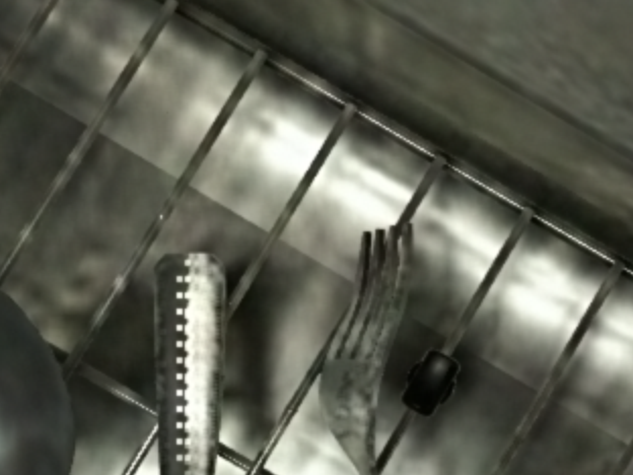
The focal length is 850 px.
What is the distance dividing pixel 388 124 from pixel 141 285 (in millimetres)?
86

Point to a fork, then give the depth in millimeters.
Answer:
(354, 400), 198 millimeters

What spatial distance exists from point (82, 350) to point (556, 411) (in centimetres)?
12.7

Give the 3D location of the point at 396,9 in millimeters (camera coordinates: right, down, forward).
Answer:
(19, -52, 203)

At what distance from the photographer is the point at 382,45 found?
8.90 inches

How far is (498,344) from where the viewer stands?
0.771 ft

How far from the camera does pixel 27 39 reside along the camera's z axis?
9.58 inches

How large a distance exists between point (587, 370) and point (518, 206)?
0.175 feet

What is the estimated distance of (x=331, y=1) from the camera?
0.224 metres

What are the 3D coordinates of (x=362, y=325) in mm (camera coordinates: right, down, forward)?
(11, 22, 209)

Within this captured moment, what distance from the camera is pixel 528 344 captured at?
233 mm

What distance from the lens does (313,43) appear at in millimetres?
239

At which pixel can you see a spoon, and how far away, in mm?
(3, 435), 227 mm

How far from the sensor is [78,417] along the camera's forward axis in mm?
255

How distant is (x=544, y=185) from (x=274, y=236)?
0.073 meters

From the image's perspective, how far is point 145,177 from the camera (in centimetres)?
25.9
